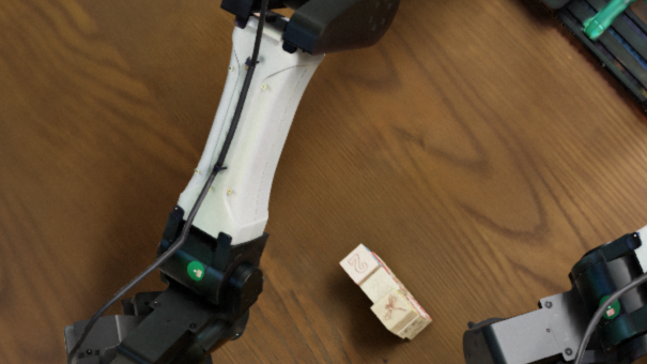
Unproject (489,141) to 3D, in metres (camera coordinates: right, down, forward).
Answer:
(0.174, -0.042, 1.355)

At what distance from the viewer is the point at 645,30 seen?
1318 millimetres

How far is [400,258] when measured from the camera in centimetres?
134.9

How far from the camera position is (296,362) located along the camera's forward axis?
135.2 cm

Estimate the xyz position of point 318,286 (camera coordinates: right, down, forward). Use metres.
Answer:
(-0.005, 0.110, 1.368)

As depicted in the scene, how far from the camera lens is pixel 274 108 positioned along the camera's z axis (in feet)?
3.419

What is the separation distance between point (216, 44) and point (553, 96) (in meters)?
0.390

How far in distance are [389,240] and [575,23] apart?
30.0 centimetres

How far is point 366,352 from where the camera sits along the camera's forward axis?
133.3cm

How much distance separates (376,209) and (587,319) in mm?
453

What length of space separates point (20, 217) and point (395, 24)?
0.474 m

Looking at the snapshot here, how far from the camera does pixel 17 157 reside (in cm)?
152.0

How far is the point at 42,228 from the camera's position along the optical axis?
148.5 cm

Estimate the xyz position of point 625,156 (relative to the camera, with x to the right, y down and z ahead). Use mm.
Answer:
(307, -26, 1307)

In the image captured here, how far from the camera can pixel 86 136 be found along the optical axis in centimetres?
150.1

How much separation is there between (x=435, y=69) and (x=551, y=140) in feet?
0.499

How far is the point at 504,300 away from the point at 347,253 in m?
0.176

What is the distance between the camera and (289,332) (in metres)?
1.364
